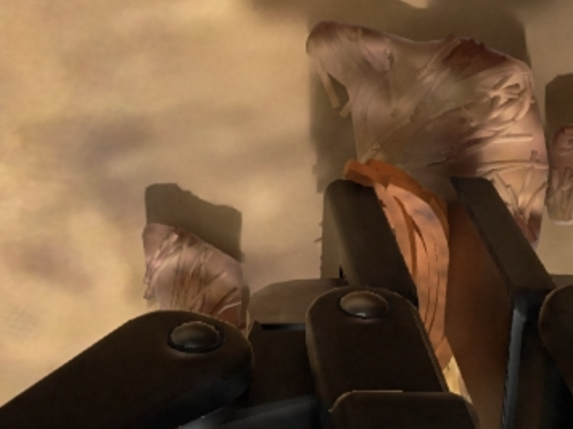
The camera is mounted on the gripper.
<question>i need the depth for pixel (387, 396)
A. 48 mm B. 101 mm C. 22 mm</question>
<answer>B.</answer>
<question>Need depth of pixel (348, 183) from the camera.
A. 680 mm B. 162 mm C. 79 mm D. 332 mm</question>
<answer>B.</answer>
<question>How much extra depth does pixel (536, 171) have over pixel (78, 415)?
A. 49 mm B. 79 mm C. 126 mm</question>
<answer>B.</answer>
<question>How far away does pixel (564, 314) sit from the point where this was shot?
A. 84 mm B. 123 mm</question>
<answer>B.</answer>
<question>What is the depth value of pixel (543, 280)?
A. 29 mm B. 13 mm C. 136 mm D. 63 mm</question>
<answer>C.</answer>
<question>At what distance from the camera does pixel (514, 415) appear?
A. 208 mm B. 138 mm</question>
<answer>B.</answer>
